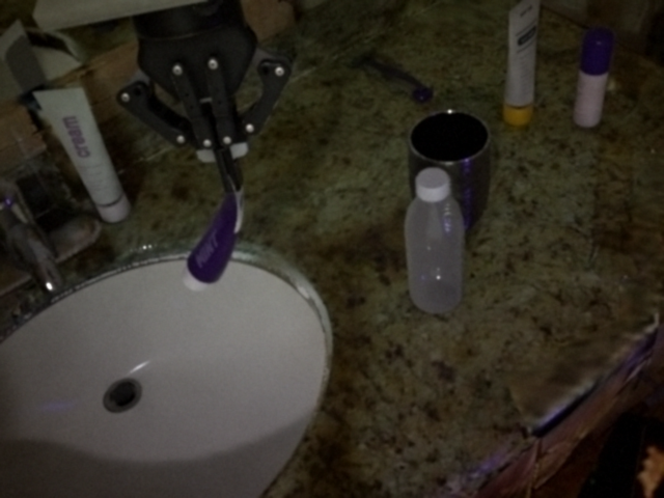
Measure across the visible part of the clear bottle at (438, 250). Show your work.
True size ≈ 5.1 cm
Edges: (406, 250), (464, 250)
Size in pixels = 464 − 406 = 58 px
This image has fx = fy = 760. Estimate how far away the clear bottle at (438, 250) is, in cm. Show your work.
Depth = focal length × true size / size in pixels = 760 × 5.1 / 58 = 66.8 cm
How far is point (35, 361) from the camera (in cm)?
86.2
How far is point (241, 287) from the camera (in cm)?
88.1
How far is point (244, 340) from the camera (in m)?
0.899
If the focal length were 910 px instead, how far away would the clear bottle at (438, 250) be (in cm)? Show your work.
Depth = focal length × true size / size in pixels = 910 × 5.1 / 58 = 80.0 cm
